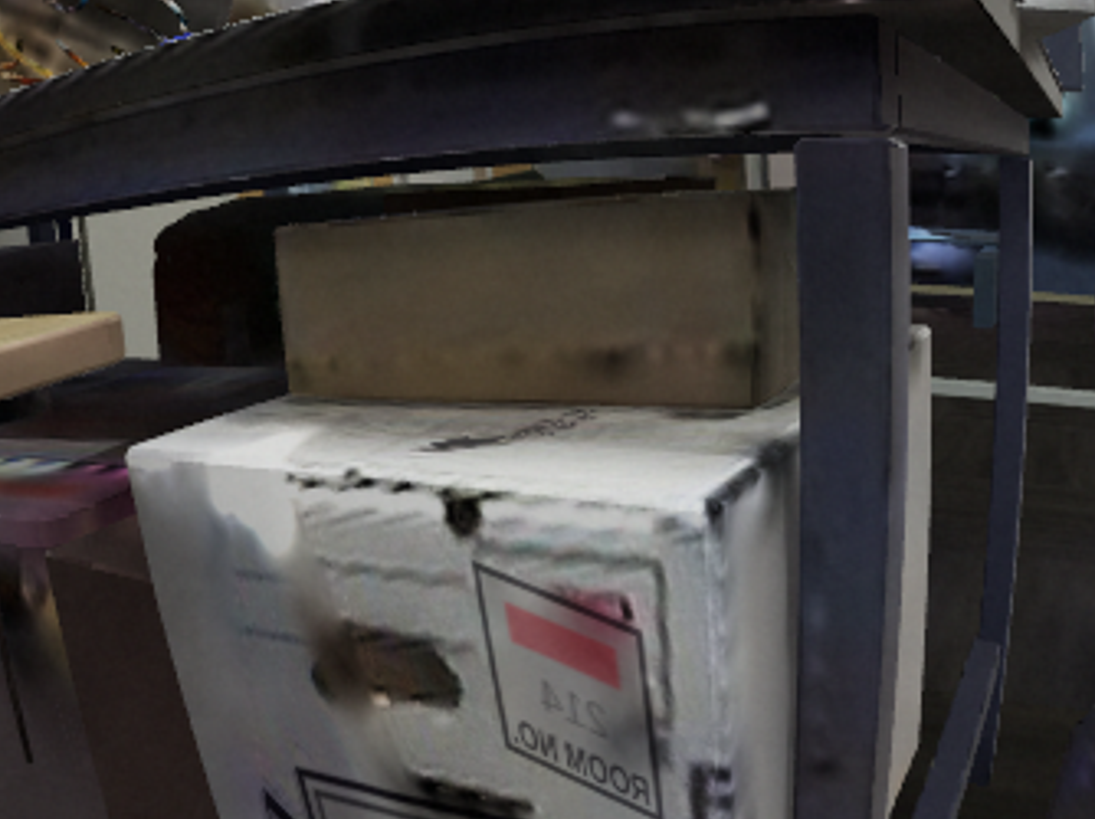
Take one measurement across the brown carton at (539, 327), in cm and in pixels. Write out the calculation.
Physical span ≈ 9.8 cm
Edge pixels: (535, 200), (542, 402)
Apparent span = √((542 − 535)² + (402 − 200)²) = 202 px
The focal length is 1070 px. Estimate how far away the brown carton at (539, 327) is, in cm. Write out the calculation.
Depth = focal length × physical span / apparent span = 1070 × 9.8 / 202 = 51.9 cm
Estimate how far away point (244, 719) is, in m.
0.541
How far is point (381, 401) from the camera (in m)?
0.572
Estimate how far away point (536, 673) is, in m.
0.422
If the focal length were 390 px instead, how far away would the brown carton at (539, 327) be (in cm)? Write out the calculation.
Depth = focal length × physical span / apparent span = 390 × 9.8 / 202 = 18.9 cm
